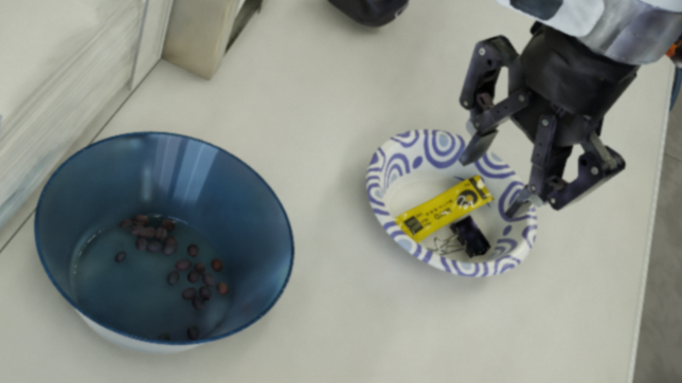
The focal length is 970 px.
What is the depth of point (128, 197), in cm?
71.9
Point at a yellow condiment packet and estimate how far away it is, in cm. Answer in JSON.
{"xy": [478, 196], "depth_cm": 83.3}
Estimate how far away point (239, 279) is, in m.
0.710
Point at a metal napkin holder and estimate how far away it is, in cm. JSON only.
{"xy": [196, 48], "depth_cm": 83.1}
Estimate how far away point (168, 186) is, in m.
0.726
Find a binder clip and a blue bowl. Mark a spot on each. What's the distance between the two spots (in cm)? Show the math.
Binder clip: at (481, 247), depth ~ 80.1 cm
Blue bowl: at (90, 239), depth ~ 70.5 cm
Offset across the image ~ 30.0 cm
Depth offset = 80.1 - 70.5 = 9.6 cm
Total distance = sqrt(offset across the image**2 + depth offset**2) = sqrt(30.0**2 + 9.6**2) = 31.5 cm
